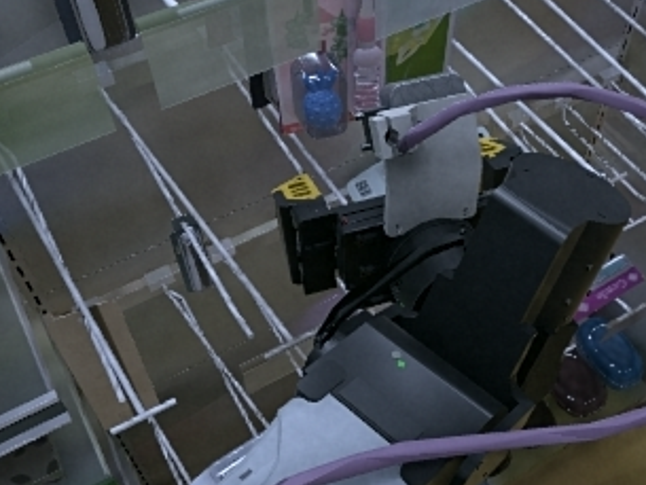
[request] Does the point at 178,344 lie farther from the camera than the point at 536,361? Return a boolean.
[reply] True
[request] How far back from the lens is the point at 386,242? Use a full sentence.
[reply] The point at 386,242 is at a depth of 46.0 cm.
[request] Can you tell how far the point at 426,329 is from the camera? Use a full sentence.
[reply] The camera depth at the point at 426,329 is 37.6 cm.
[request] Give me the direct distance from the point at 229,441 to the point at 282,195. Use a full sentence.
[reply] Measured point to point, the point at 229,441 and the point at 282,195 are 110.1 cm apart.
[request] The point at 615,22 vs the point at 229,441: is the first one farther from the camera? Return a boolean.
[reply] False
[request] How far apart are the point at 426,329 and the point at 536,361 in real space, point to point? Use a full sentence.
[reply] Between the point at 426,329 and the point at 536,361, the distance is 5.2 cm.
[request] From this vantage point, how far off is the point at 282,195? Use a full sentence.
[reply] The estimated depth of the point at 282,195 from the camera is 49.1 cm.
